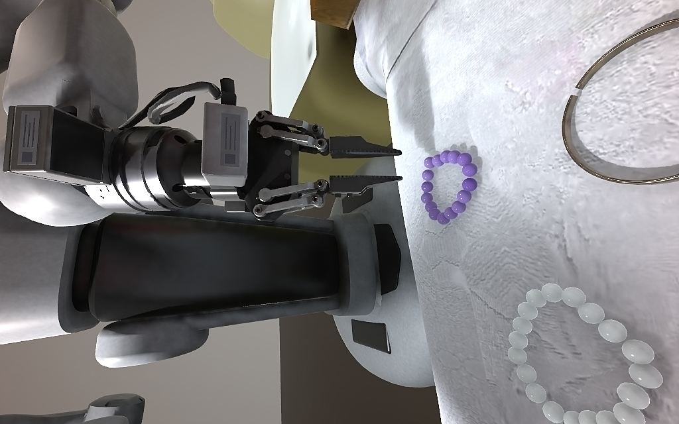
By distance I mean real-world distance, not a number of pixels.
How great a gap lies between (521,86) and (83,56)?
1.226 ft

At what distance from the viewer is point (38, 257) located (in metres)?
0.34

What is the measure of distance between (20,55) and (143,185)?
224 millimetres

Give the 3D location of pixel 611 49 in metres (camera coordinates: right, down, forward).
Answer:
(0.122, -0.073, 0.130)

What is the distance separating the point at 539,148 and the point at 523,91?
0.04 metres

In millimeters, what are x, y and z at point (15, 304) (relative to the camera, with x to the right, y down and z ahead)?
(-365, 104, 327)

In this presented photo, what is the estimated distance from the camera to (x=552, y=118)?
158mm

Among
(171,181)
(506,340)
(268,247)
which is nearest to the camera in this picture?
(506,340)

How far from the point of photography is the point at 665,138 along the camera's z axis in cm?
11.9

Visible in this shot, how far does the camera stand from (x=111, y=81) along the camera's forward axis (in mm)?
294

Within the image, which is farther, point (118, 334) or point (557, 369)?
point (118, 334)

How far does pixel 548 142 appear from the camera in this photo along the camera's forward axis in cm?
16.0

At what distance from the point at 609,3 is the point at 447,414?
29.0 cm

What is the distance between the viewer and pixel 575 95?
5.69 inches

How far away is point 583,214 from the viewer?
0.14m

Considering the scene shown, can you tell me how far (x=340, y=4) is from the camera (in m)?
0.43

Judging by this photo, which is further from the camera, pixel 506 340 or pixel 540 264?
pixel 506 340
